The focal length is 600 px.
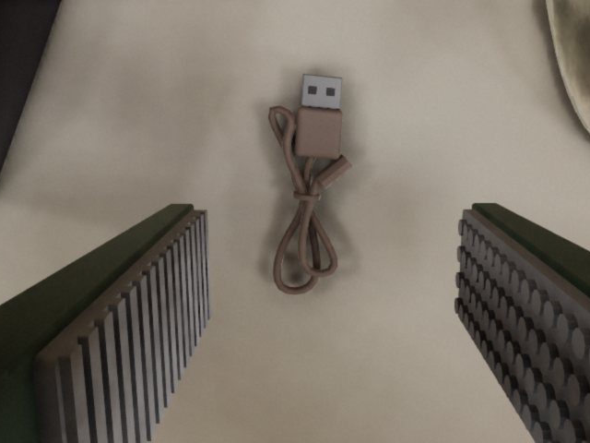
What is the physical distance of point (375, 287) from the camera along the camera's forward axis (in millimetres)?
199

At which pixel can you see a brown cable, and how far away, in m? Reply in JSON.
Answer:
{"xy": [318, 101], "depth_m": 0.180}

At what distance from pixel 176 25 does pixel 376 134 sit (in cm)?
7.0

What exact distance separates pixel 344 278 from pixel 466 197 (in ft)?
0.155

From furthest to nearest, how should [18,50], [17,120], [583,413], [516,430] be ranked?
[516,430] > [17,120] > [18,50] > [583,413]

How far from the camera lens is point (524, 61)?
18.2 centimetres

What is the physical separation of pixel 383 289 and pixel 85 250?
0.327ft

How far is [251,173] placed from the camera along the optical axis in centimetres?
19.3

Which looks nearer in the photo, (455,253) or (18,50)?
(18,50)

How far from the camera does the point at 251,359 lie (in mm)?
206

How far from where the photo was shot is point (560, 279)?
7.2 cm

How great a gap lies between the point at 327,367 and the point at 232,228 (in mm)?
58

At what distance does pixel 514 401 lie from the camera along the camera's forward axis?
0.081 m

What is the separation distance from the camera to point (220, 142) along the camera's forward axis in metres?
0.191

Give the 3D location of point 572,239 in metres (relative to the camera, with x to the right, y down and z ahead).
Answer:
(0.089, 0.006, 0.193)

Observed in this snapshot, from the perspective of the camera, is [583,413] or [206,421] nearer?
[583,413]

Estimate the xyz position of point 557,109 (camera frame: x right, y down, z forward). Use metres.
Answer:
(0.081, -0.034, 0.185)

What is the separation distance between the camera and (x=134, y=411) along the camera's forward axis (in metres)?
0.072
